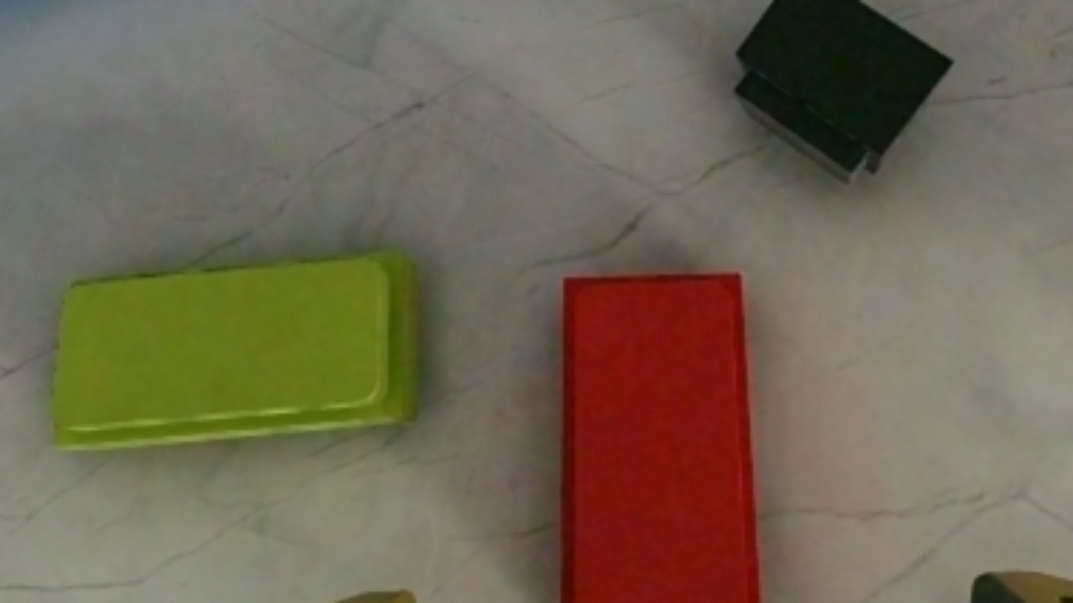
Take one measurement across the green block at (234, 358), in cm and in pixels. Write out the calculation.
True size ≈ 3.1 cm
Opposite edges: (226, 266), (241, 435)
Size in pixels = √((241 - 226)² + (435 - 266)²) = 170 px
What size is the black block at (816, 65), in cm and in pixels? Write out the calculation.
True size ≈ 3.2 cm
Opposite edges: (756, 22), (909, 130)
Size in pixels = √((909 - 756)² + (130 - 22)²) = 187 px
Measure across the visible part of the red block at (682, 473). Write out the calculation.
True size ≈ 3.2 cm
Opposite edges: (560, 476), (752, 472)
Size in pixels = √((752 - 560)² + (476 - 472)²) = 192 px
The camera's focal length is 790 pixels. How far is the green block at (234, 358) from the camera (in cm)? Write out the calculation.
Distance from the camera = focal length · true size / size in pixels = 790 · 3.1 / 170 = 14.4 cm
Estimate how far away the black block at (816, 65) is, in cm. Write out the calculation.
Distance from the camera = focal length · true size / size in pixels = 790 · 3.2 / 187 = 13.5 cm
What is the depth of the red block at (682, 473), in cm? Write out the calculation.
Distance from the camera = focal length · true size / size in pixels = 790 · 3.2 / 192 = 13.2 cm
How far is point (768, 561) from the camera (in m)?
0.14
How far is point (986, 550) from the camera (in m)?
0.14
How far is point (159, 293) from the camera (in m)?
0.14
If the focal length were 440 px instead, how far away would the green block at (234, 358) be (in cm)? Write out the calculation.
Distance from the camera = focal length · true size / size in pixels = 440 · 3.1 / 170 = 8.0 cm
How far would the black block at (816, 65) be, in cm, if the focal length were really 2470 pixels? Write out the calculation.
Distance from the camera = focal length · true size / size in pixels = 2470 · 3.2 / 187 = 42.3 cm
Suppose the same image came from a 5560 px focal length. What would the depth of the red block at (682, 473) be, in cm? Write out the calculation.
Distance from the camera = focal length · true size / size in pixels = 5560 · 3.2 / 192 = 92.7 cm
